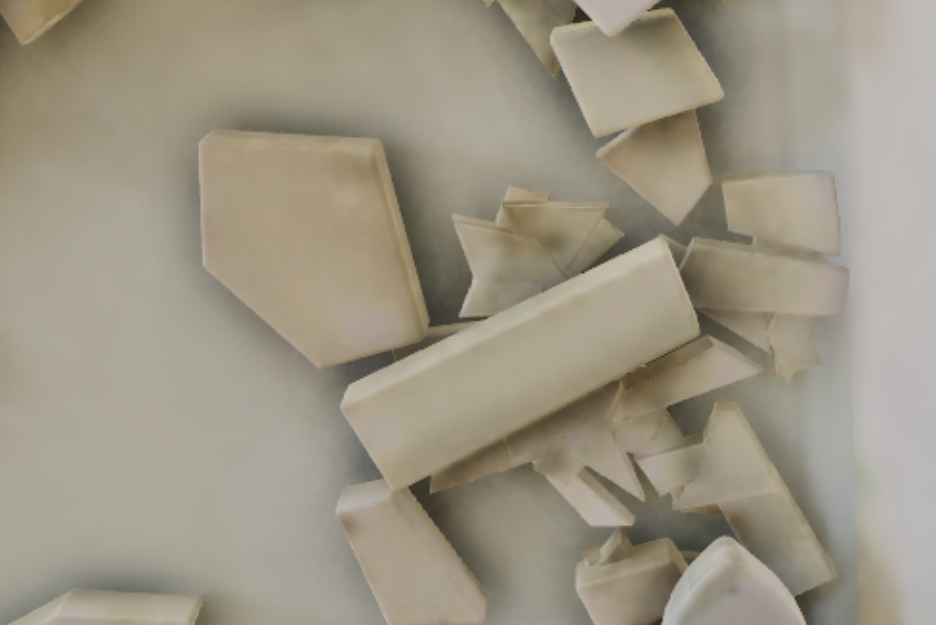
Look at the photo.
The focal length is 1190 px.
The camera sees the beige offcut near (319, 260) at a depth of 3.5 inches.
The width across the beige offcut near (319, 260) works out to 0.6 inches.
